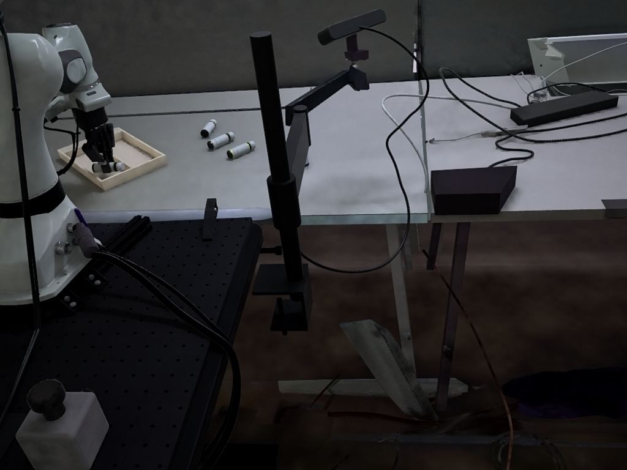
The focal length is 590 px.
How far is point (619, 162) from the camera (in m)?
1.312
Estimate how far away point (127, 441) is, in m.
0.767
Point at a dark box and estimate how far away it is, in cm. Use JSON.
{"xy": [453, 196], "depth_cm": 117.7}
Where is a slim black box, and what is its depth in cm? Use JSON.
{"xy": [570, 105], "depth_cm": 152.2}
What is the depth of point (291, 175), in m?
0.915
